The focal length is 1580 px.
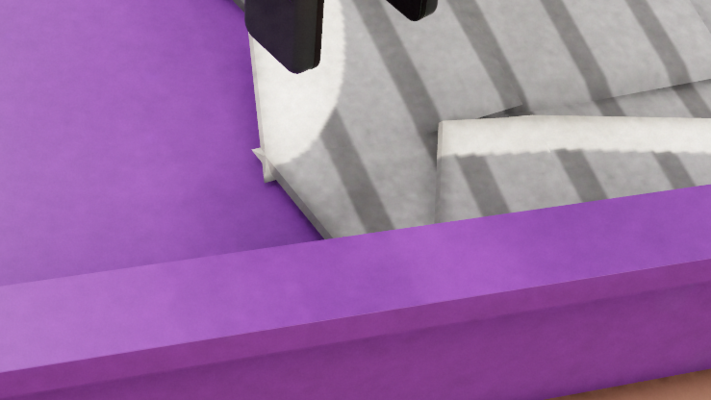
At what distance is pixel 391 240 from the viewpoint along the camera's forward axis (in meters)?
0.340

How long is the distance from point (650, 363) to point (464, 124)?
0.280 feet

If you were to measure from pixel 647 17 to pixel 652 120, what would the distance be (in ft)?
0.148

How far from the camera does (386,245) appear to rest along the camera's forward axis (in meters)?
0.339

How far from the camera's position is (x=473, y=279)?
33.5 centimetres

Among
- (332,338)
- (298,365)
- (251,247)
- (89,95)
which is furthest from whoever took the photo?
(89,95)

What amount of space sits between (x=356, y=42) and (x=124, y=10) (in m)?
0.074

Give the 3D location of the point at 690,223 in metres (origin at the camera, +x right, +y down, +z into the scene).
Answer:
(0.075, 0.005, 0.356)

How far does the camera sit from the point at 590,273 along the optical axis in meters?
0.340

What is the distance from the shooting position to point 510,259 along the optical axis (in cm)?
34.1

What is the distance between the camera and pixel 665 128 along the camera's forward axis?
44.0 centimetres

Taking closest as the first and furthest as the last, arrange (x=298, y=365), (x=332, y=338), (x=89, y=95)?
1. (x=332, y=338)
2. (x=298, y=365)
3. (x=89, y=95)

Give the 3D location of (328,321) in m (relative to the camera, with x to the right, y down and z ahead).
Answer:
(-0.005, 0.025, 0.322)

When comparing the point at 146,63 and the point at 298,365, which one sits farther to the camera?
the point at 146,63

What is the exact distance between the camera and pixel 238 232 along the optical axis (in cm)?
41.7

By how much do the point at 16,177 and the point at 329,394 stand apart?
0.114m

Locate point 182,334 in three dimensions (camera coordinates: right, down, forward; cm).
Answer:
(-3.4, 2.7, 31.5)

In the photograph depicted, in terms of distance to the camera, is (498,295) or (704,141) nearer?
(498,295)

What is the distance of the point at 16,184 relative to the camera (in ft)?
1.379

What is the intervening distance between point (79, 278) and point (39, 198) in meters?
0.100

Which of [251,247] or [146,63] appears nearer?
[251,247]

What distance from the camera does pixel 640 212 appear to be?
0.356 meters

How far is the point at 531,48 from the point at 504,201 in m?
0.063
